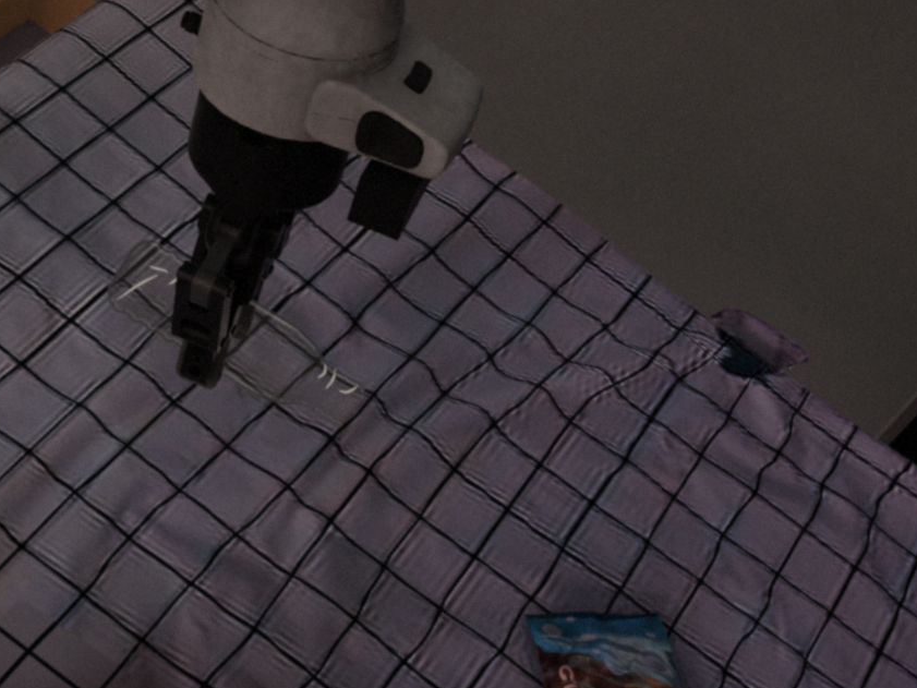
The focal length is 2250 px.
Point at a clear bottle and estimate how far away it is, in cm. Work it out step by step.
Position in the image: (277, 375)
Edges: (272, 401), (310, 338)
Size in pixels = sqrt((310 - 272)**2 + (401 - 338)**2) = 74 px
True size ~ 3.7 cm
Depth = focal length * true size / size in pixels = 2250 * 3.7 / 74 = 112.5 cm
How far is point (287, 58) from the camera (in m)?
0.978
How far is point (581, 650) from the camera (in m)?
1.227
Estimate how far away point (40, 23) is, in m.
2.271
